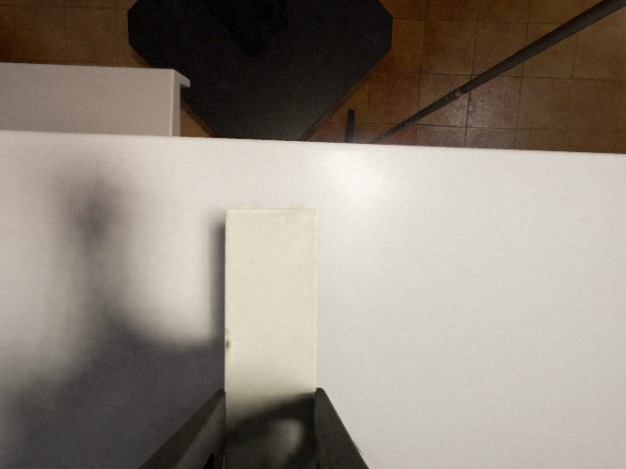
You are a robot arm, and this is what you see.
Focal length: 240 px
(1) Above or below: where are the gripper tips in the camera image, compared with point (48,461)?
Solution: above
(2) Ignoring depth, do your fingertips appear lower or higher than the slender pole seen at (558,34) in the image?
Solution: lower
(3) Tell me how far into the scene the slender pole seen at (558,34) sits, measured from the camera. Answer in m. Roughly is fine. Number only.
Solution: 0.16
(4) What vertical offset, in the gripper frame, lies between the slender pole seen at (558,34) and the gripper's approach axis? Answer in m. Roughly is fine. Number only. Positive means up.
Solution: +0.17
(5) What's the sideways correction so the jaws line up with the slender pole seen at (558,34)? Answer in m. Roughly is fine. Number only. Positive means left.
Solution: -0.18
